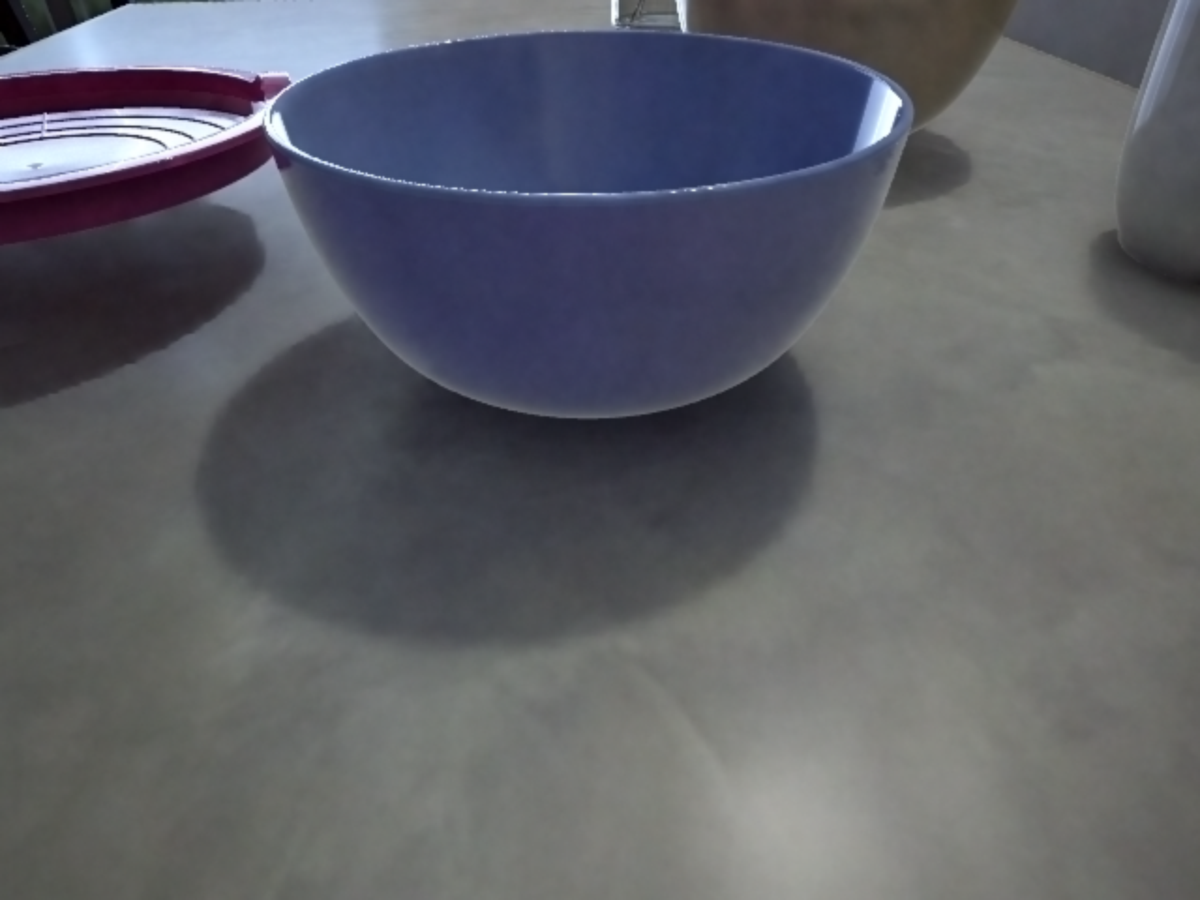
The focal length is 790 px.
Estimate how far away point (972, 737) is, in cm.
13.4
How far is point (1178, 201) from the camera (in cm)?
25.4
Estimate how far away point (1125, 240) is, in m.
0.28
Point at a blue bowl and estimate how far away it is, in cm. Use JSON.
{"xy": [505, 265], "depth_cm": 14.2}
